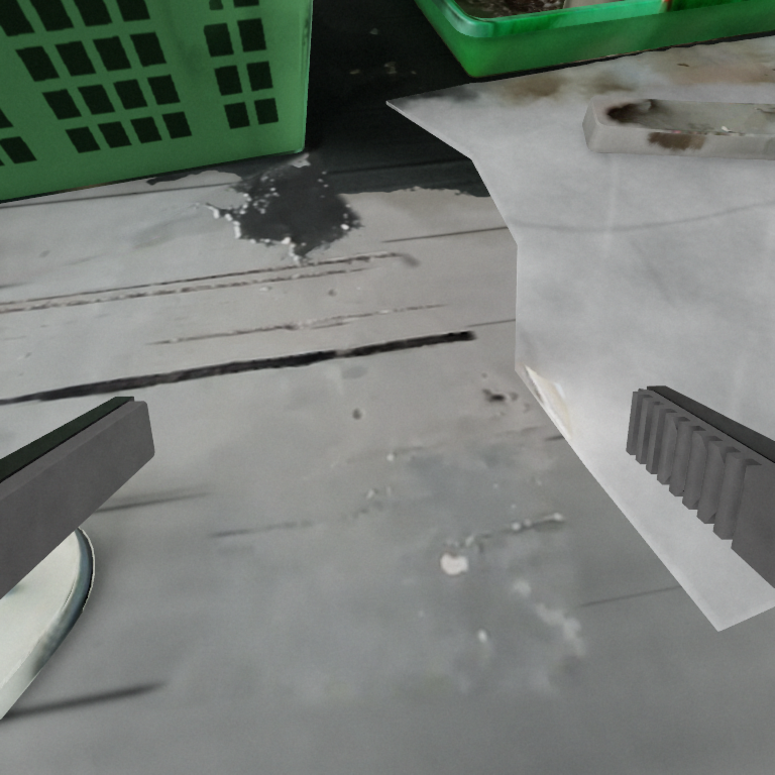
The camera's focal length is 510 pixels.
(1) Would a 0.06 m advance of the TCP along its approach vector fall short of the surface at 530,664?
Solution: Yes
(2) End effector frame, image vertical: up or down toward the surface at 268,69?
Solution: Up
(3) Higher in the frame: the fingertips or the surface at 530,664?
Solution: The fingertips
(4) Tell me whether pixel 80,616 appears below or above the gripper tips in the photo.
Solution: Below
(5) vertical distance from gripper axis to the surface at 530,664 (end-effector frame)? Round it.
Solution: Down by 0.17 m
